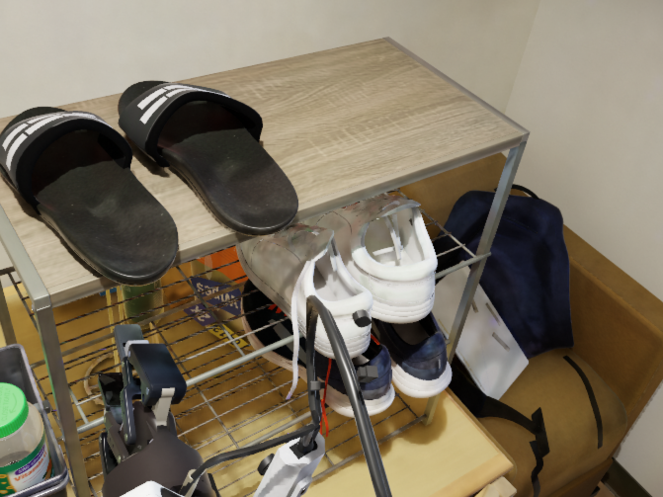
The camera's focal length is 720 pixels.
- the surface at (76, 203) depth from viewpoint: 26.9 inches
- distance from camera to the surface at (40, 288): 24.4 inches
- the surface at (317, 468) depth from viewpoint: 48.6 inches
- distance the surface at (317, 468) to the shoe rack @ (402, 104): 25.6 inches
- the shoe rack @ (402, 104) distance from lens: 36.8 inches
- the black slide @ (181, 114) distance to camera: 32.3 inches
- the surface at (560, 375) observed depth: 72.4 inches
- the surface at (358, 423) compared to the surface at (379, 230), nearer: the surface at (358, 423)
